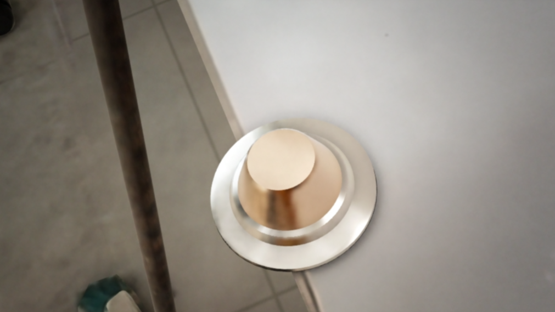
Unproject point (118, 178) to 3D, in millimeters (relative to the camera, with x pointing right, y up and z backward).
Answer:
(-221, -31, -1091)

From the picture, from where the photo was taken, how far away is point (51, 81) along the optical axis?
1.194 m

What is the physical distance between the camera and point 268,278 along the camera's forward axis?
0.983 metres

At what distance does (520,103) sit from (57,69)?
1.072 m

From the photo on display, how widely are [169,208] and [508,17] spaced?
2.816 ft

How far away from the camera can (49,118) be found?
45.73 inches

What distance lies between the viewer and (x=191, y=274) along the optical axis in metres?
1.003

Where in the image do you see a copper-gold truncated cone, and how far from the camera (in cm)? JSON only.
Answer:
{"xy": [278, 219], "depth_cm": 19.9}

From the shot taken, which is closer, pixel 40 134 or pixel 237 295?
pixel 237 295

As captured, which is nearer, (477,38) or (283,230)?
(283,230)

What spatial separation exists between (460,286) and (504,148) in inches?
1.61

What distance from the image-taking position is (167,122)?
112.2cm

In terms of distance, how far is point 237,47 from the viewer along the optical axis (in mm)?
242

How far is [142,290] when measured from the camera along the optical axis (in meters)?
1.005

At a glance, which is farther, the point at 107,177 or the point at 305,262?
the point at 107,177

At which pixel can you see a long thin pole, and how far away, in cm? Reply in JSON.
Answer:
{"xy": [125, 109], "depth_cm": 50.0}

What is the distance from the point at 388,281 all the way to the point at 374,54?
7.0 cm

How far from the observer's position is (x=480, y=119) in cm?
21.6

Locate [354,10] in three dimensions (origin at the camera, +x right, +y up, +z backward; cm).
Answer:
(2.4, 4.5, -24.1)
